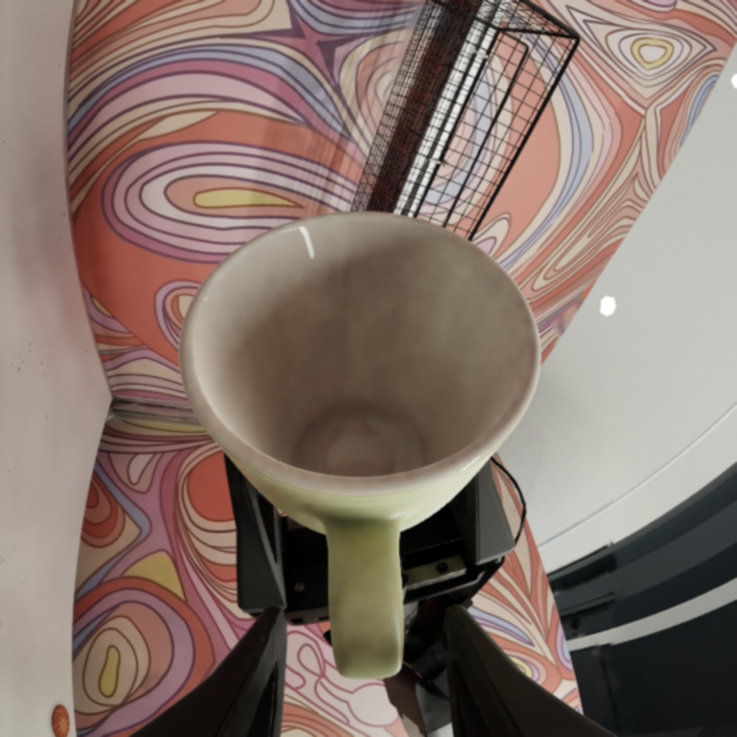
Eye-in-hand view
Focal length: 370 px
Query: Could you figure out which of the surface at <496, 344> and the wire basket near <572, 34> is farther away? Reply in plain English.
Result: Measured from the camera, the farther of the surface at <496, 344> and the wire basket near <572, 34> is the wire basket near <572, 34>.
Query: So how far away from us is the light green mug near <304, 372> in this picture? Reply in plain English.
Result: The scene depth at the light green mug near <304, 372> is 14.8 cm.
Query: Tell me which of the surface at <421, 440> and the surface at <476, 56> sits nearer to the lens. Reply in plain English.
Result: Depth-wise, of the surface at <421, 440> and the surface at <476, 56>, the nearer is the surface at <421, 440>.
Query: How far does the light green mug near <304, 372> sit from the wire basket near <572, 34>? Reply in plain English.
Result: As the crow flies, the wire basket near <572, 34> to the light green mug near <304, 372> is 31.6 cm.
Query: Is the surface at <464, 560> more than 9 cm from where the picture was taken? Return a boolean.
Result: true
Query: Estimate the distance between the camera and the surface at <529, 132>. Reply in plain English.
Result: The surface at <529, 132> sits 23.7 cm from the camera.
